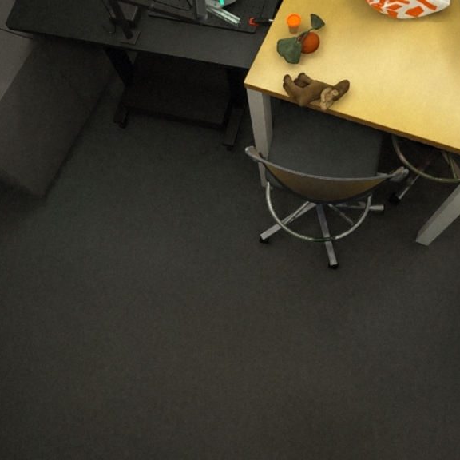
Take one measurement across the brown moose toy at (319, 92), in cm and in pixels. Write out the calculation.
Physical size ≈ 20.8 cm
Endpoints: (282, 86), (342, 96)
Size in pixels = √((342 − 282)² + (96 − 86)²) = 61 px
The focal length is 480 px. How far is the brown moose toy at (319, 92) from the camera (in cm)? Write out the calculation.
Depth = focal length × physical size ÷ size in pixels = 480 × 20.8 ÷ 61 = 163.7 cm
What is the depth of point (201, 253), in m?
2.579
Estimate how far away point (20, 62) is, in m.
2.250
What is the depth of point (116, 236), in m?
2.676
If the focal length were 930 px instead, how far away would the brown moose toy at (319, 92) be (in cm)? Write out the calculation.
Depth = focal length × physical size ÷ size in pixels = 930 × 20.8 ÷ 61 = 317.1 cm
